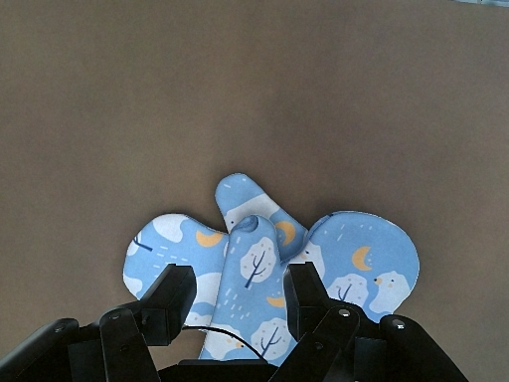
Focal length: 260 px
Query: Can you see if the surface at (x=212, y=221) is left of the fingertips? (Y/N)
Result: Y
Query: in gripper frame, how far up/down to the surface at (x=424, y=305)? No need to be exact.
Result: down: 9cm
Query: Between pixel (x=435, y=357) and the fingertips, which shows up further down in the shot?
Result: pixel (x=435, y=357)
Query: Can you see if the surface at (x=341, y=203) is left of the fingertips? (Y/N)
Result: N
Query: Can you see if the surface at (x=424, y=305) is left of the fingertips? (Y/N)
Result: N
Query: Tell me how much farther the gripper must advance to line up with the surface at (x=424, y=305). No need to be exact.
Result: ~11cm
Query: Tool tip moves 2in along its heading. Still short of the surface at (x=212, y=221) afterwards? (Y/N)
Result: Y
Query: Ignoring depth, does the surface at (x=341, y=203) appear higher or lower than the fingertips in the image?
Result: higher
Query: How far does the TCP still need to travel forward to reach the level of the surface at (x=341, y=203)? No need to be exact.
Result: ~11cm
